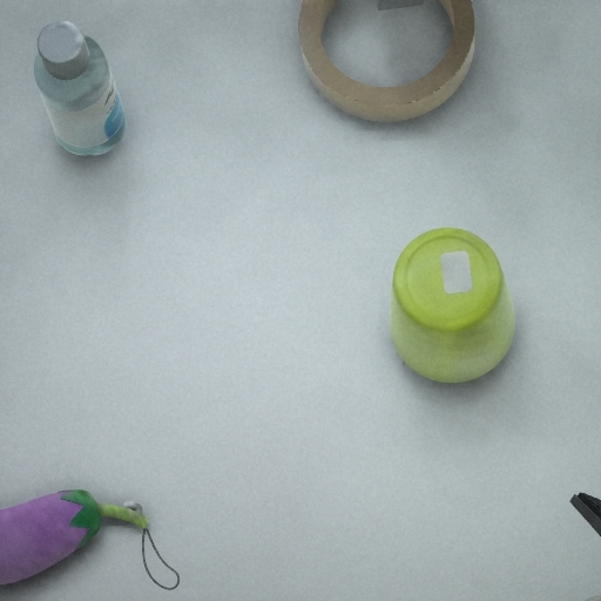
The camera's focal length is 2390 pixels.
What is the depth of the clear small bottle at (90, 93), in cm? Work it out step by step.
Actual size: about 4.0 cm
Edge pixels: (46, 110), (116, 84)
Apparent size = sqrt((116 - 46)^2 + (110 - 84)^2) = 75 px
Distance from the camera = focal length * actual size / apparent size = 2390 * 4.0 / 75 = 127.5 cm
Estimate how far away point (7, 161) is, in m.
1.344
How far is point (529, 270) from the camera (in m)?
1.305
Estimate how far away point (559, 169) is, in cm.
132.1
